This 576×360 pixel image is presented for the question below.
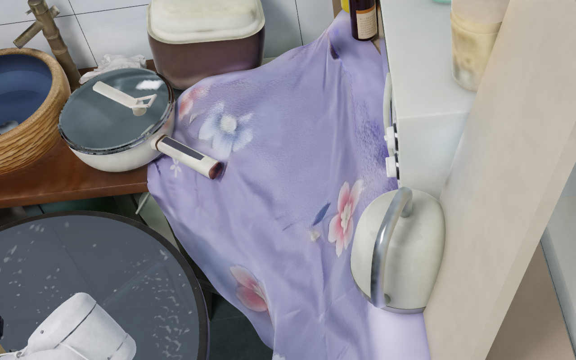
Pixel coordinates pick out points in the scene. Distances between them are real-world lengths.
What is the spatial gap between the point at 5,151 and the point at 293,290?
800 millimetres

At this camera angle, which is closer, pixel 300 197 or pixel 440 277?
pixel 440 277

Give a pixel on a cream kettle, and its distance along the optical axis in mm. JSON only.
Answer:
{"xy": [381, 242], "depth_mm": 1116}

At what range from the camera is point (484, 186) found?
1.06 m

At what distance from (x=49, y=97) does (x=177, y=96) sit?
323 mm

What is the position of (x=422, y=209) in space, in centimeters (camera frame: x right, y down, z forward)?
(21.8, 4.8, 119.8)

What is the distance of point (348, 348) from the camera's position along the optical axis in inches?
52.20

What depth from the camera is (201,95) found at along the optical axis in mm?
1820

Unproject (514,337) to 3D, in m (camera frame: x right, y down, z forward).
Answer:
(0.368, 0.256, 1.204)

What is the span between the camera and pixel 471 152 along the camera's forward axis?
44.22 inches

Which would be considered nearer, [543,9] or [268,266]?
[543,9]

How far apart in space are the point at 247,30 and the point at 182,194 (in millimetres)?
436

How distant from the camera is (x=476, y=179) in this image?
3.595 feet

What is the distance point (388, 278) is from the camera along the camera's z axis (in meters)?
1.20

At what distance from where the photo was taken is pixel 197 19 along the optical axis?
1785mm

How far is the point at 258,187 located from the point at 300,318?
334 millimetres

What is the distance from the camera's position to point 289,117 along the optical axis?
1813 millimetres

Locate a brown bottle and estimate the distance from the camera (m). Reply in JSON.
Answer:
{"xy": [367, 20], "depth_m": 1.682}

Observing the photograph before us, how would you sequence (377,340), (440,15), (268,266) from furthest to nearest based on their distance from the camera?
(268,266)
(440,15)
(377,340)
